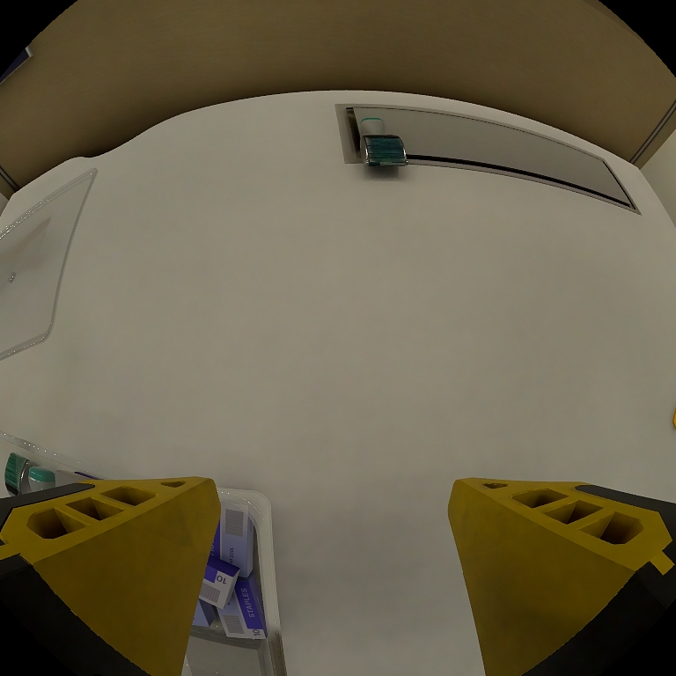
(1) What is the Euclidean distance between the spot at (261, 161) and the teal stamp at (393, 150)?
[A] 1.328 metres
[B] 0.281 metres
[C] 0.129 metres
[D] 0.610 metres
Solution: [C] 0.129 metres
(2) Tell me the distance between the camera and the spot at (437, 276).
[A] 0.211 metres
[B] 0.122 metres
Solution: [A] 0.211 metres
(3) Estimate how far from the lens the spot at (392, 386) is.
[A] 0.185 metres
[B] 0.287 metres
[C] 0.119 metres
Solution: [A] 0.185 metres
